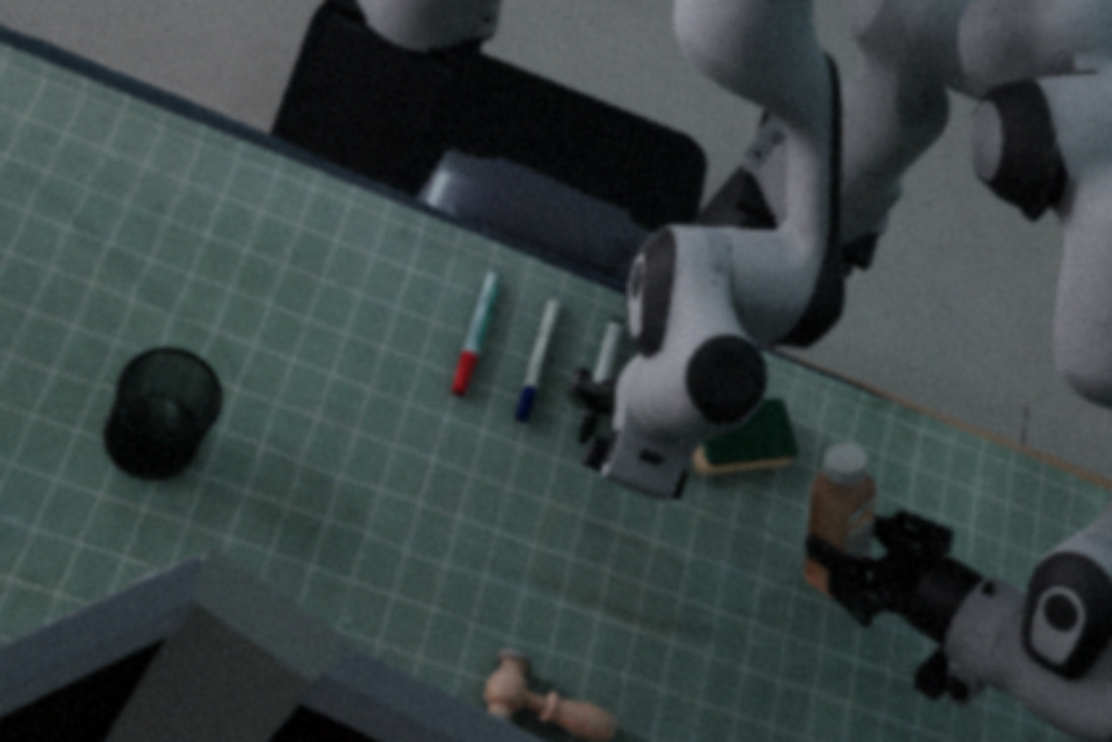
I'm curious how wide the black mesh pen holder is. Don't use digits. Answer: eight centimetres
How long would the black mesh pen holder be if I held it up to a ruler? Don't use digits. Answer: thirteen centimetres
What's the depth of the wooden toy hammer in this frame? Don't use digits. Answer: one hundred sixty-eight centimetres
